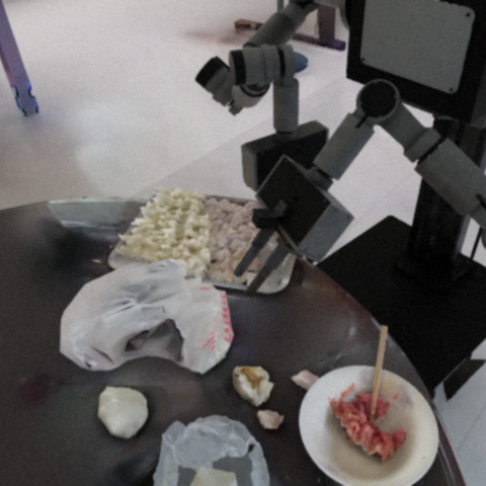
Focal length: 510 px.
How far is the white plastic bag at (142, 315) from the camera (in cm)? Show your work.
Physical span ≈ 27.3 cm
Endpoints: (62, 314), (229, 317)
Span in the image = √((229 − 62)² + (317 − 314)²) = 167 px
Depth = focal length × physical span ÷ span in the image = 510 × 27.3 ÷ 167 = 83.4 cm
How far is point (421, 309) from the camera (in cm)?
141.8
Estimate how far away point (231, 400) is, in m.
0.76
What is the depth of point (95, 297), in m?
0.83
